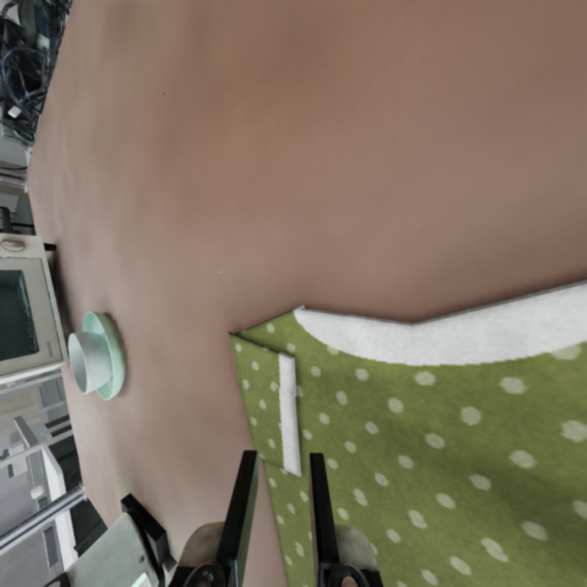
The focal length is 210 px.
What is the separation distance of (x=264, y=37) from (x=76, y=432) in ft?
3.834

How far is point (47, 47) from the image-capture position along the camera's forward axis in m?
0.454

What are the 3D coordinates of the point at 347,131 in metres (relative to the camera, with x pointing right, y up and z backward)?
(0.035, 0.106, -0.136)

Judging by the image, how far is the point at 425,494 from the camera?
0.128 meters

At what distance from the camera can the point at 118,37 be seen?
11.23 inches

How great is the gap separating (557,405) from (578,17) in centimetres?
16.3

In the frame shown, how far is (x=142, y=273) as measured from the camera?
32.0 centimetres

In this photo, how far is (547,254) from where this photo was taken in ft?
0.310

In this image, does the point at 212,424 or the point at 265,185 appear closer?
the point at 265,185

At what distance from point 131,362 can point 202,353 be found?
0.771 feet

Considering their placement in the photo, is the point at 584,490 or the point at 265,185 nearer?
the point at 584,490

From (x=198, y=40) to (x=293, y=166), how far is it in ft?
0.589

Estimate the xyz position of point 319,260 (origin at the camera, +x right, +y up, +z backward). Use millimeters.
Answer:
(19, 25, -157)

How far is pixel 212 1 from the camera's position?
0.188 meters

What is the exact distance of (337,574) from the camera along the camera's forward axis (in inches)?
2.40

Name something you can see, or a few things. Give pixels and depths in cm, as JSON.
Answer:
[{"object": "grey bowl", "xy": [89, 355], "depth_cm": 36.9}, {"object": "green plate", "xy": [90, 322], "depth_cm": 45.7}]

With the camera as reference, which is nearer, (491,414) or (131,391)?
(491,414)

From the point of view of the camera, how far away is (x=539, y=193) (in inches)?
3.70
